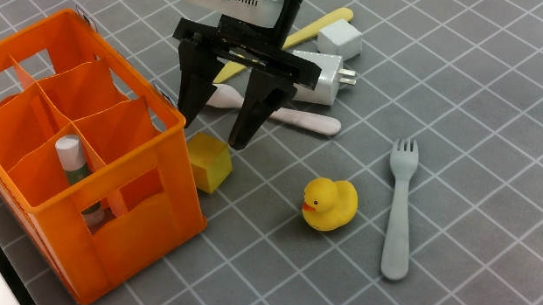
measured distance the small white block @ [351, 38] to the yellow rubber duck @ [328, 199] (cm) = 21.7
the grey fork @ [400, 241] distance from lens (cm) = 66.3
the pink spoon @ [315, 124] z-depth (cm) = 76.3
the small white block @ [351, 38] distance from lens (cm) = 80.9
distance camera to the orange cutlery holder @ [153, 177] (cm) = 71.7
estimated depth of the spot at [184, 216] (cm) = 67.3
